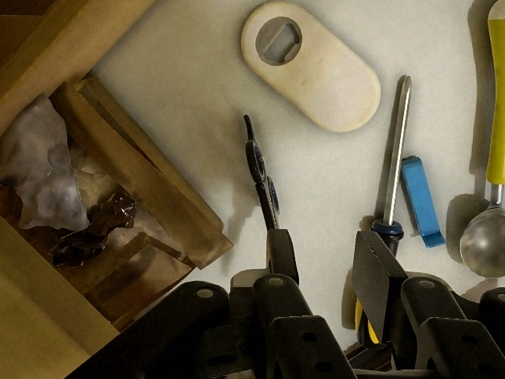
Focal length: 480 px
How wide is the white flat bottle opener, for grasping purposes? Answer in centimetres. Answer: 5 centimeters.
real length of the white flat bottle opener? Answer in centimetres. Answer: 10 centimeters.
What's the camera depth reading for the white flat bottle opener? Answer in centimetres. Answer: 31 centimeters.
